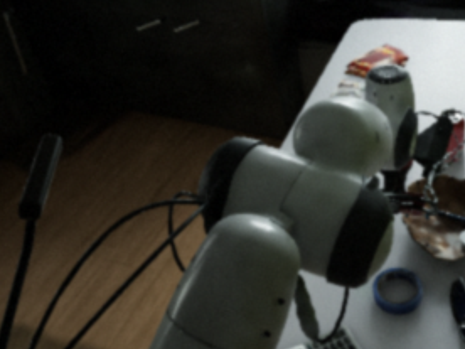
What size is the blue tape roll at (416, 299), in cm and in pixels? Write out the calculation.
Physical size ≈ 9.4 cm
Edge pixels: (374, 291), (422, 291)
Apparent size = 422 - 374 = 48 px
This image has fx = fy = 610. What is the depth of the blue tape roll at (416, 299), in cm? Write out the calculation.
Distance from the camera = focal length * physical size / apparent size = 610 * 9.4 / 48 = 119.5 cm
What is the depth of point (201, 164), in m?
2.822
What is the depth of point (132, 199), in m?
2.688
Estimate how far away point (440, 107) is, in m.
1.689
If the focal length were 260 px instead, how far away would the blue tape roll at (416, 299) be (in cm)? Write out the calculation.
Distance from the camera = focal length * physical size / apparent size = 260 * 9.4 / 48 = 50.9 cm
